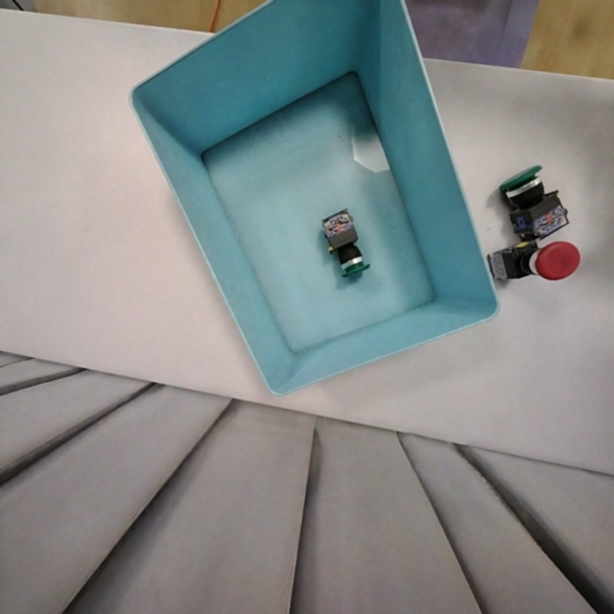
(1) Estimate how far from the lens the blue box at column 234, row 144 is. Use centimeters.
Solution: 29.1
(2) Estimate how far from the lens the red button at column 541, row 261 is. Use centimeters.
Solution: 21.9
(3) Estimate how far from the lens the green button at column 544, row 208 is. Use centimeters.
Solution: 25.2
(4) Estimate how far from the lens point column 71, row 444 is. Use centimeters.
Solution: 24.4
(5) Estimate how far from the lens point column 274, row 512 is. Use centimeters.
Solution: 19.2
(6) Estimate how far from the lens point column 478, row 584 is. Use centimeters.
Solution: 17.2
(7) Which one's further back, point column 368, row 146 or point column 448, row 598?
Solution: point column 368, row 146
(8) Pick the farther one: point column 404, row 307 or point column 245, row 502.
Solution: point column 404, row 307
